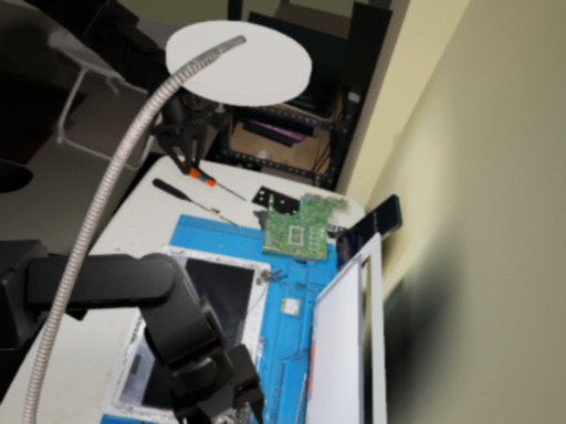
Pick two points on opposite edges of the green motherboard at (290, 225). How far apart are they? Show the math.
True span ~ 11.7 cm
Opposite edges: (265, 222), (327, 231)
Apparent span = sqrt((327 - 265)**2 + (231 - 222)**2) = 63 px
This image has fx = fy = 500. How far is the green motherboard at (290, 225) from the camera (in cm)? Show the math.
Distance = focal length * true span / apparent span = 500 * 11.7 / 63 = 92.9 cm
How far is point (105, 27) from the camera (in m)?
0.92
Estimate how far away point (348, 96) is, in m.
1.60
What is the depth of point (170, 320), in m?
0.53
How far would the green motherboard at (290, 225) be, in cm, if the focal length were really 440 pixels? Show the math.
Distance = focal length * true span / apparent span = 440 * 11.7 / 63 = 81.7 cm
